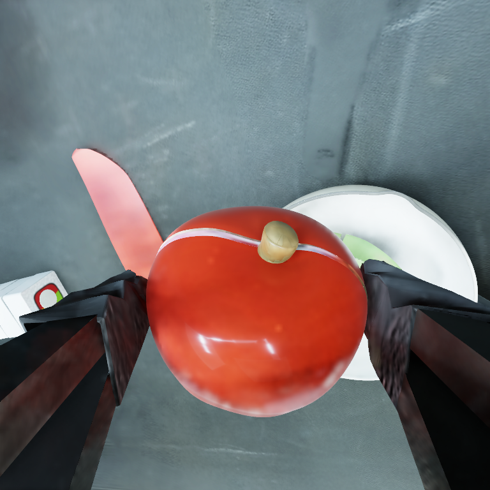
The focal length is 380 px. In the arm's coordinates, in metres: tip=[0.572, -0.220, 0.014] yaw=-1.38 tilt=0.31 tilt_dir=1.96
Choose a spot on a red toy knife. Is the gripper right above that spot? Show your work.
Red toy knife: pixel (127, 219)
Spot straight below the gripper: (272, 248)
Offset right in the picture ≈ -0.130 m
Offset up in the picture ≈ -0.050 m (measured in the arm's xy plane; from this camera angle, the point appears above the landing spot)
Picture right, in the arm's axes = (cos(yaw), sin(yaw)) = (cos(-1.38), sin(-1.38)) = (0.190, -0.982)
Picture up, in the arm's axes = (-sin(yaw), cos(yaw)) = (0.982, 0.190)
Move = offset right × picture right + offset up × picture up = -0.130 × (0.190, -0.982) + (-0.050) × (0.982, 0.190) = (-0.074, 0.118) m
Target = tip + move = (0.572, -0.220) + (-0.074, 0.118) = (0.498, -0.102) m
Distance to move = √((-0.074)² + 0.118²) = 0.139 m
Lined up (within 0.02 m)? 0.139 ≥ 0.02, so no
